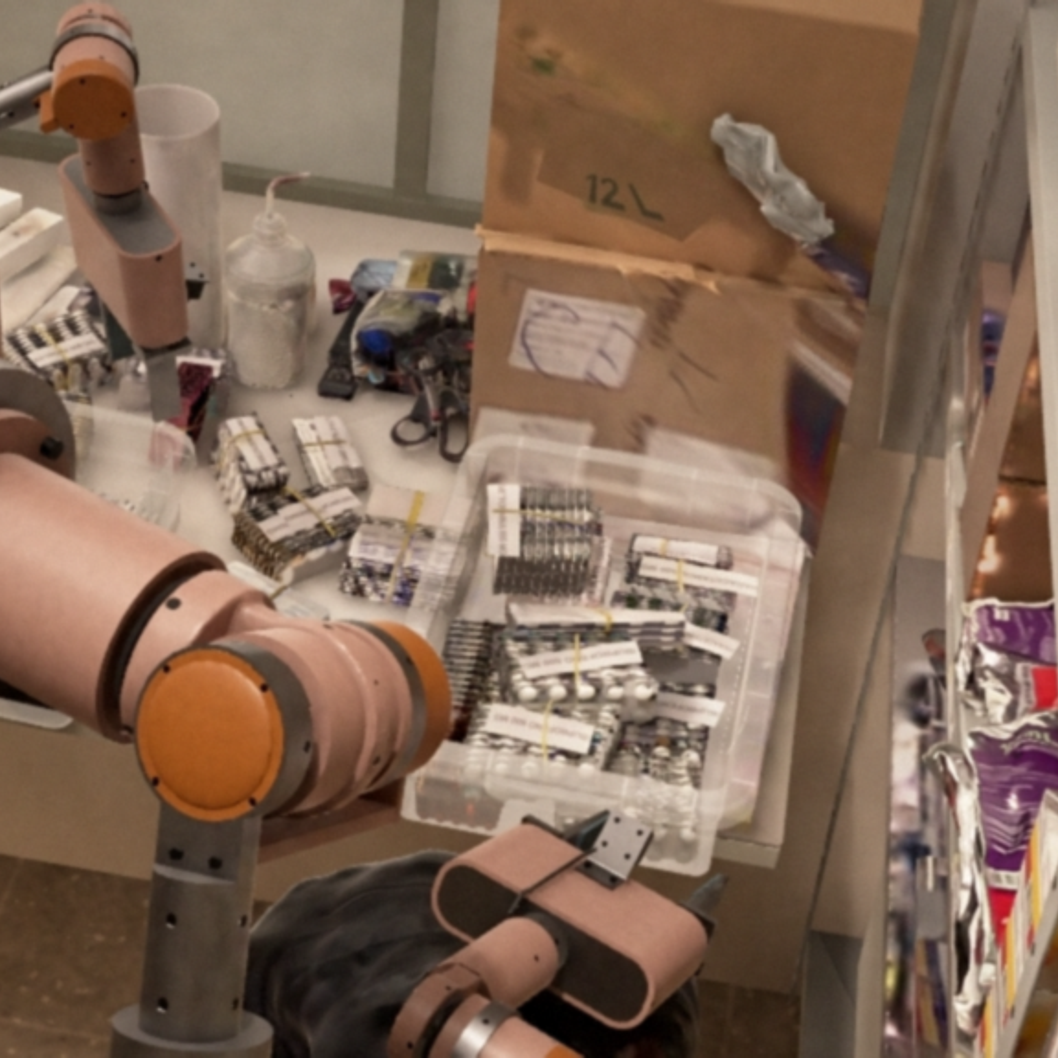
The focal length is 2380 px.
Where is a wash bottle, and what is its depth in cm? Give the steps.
Pixel: (280, 335)
Endpoints: (229, 311), (306, 311)
Span in pixels = 306 - 229 = 77 px
Real span: about 6.5 cm
Depth = focal length * real span / span in pixels = 2380 * 6.5 / 77 = 200.9 cm
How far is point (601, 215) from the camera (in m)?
1.80
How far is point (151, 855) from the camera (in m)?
2.62
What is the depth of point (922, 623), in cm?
212.2
